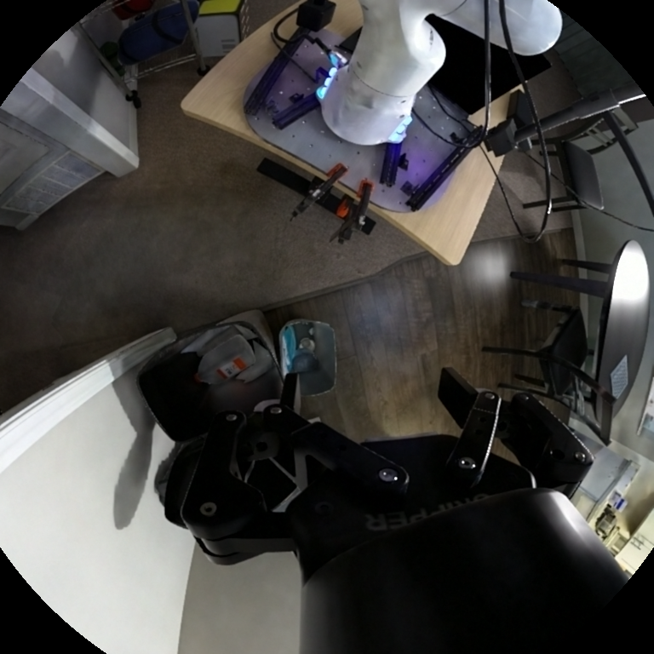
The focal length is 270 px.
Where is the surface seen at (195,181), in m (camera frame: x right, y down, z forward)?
(-0.608, -0.671, 1.030)

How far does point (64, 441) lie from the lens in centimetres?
34.7

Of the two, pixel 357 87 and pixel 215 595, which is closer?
pixel 357 87

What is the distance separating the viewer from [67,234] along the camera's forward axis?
36.08 inches

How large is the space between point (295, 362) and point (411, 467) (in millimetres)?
1069

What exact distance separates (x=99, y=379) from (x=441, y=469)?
0.792m

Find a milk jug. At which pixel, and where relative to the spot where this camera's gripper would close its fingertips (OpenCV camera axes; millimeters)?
(209, 365), offset (-452, 110, 750)

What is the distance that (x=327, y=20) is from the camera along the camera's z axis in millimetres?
320

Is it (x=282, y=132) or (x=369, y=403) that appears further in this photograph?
(x=369, y=403)

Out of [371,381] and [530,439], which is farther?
[371,381]

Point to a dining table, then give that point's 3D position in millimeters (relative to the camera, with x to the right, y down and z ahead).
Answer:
[630,328], at (1671, 7, 814)

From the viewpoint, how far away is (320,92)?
1.200 ft

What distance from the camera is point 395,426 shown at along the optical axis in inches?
57.14

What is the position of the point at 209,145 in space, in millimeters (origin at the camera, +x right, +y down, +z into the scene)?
(-560, -863, 1003)

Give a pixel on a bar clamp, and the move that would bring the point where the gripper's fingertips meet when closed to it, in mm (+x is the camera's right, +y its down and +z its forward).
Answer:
[342, 169], offset (1, -310, 259)

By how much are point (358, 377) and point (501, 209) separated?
135.6 centimetres

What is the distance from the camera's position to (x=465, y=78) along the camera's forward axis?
354mm

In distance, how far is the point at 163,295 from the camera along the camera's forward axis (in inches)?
43.24

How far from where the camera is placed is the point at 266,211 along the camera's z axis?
1122 mm

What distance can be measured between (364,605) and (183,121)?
158.1 cm

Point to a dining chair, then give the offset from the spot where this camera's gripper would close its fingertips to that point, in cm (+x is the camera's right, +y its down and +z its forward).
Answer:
(575, 157), offset (139.2, -99.7, 69.3)
